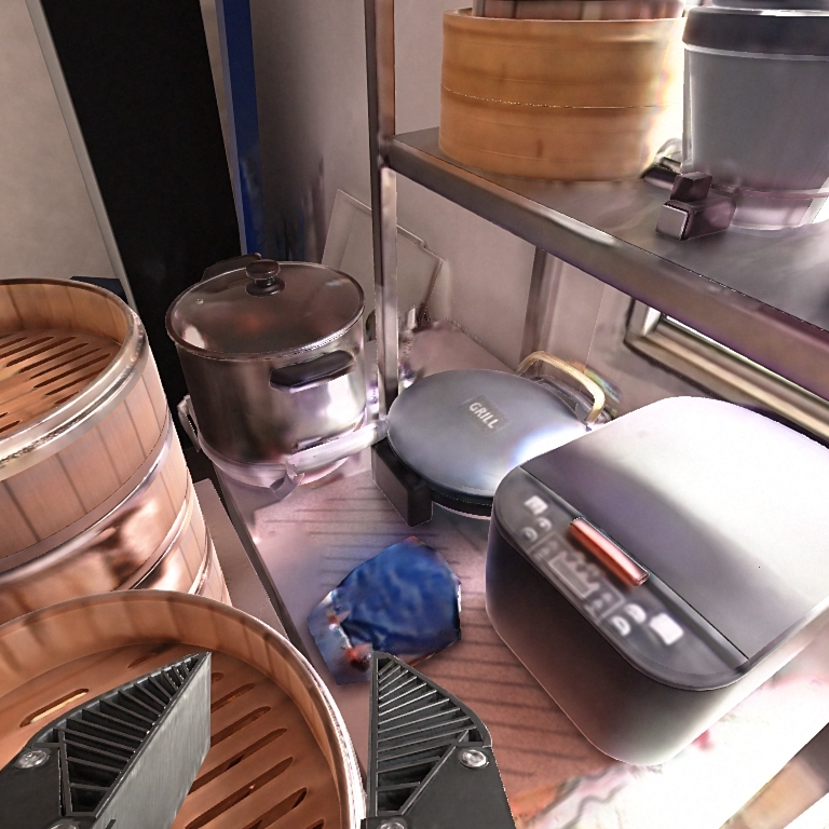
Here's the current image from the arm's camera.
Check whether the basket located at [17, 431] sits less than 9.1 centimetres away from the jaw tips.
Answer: No
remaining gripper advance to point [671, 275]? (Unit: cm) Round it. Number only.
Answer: 24
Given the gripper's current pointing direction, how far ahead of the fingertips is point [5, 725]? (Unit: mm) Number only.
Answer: 98
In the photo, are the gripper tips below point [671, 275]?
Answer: Yes
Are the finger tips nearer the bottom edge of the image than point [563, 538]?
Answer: Yes
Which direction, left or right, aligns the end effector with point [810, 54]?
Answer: right
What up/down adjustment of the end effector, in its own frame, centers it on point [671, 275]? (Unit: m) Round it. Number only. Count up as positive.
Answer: +0.16
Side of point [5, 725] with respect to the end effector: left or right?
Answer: left
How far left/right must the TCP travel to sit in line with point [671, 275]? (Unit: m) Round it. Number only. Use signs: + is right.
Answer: +0.22
